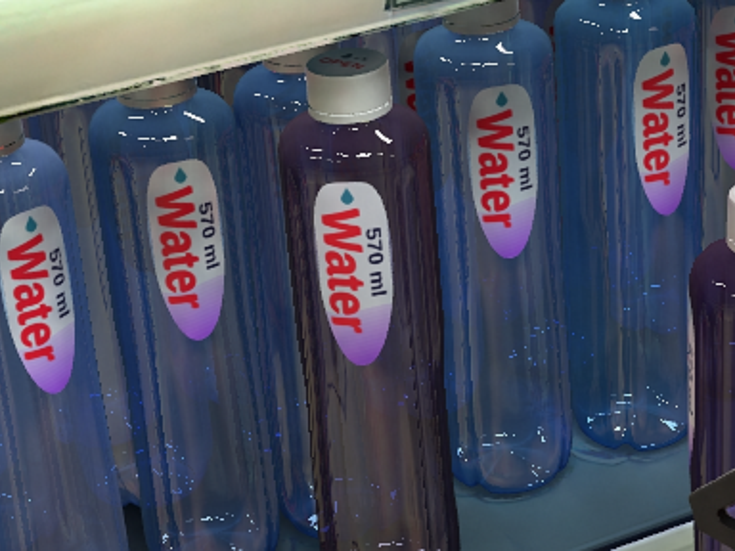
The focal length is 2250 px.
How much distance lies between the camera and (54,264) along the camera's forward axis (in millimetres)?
855

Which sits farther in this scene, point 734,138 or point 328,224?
point 734,138

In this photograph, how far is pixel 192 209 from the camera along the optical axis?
2.887 feet

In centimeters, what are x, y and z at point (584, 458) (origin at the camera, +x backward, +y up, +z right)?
(-103.1, -8.4, 10.0)

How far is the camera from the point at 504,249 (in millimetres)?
947

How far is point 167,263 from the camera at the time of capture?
0.888 m

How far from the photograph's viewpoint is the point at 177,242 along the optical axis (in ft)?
2.900

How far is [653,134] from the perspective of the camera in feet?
3.137

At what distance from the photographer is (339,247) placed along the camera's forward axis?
852 mm

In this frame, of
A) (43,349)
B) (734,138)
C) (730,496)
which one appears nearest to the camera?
(730,496)

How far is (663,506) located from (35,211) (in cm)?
32.0

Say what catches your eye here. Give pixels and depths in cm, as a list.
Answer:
- water bottle [22,278]: 84.8 cm

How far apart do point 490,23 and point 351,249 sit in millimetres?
127

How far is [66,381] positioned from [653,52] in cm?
28.0

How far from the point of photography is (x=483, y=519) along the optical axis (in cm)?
99.1

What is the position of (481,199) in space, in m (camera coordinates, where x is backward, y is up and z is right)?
(-0.937, 0.032, 0.047)

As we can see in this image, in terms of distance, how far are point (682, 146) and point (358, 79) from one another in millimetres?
191
